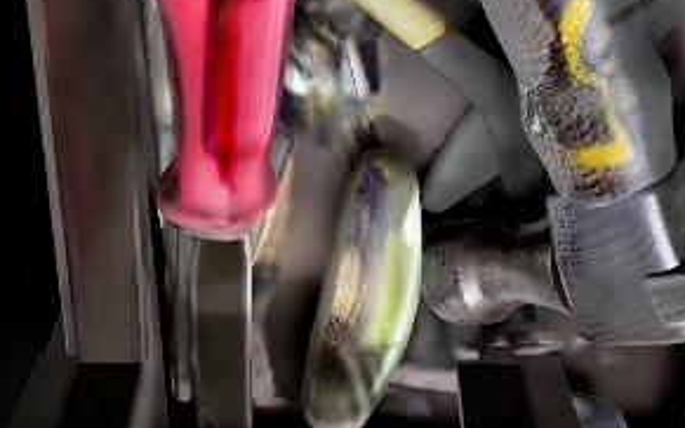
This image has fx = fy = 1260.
point 130,215 range from camera (cm): 29.8
nearer the camera, point 274,426 or point 191,116: point 191,116
point 142,205 → point 194,349 length (cm): 4.0
camera-to-point 27,302 distance (cm): 137.0
distance from point 274,426 to point 27,302 (cm): 109.0
spatial distance point 191,116 to point 130,215 (cm): 5.6
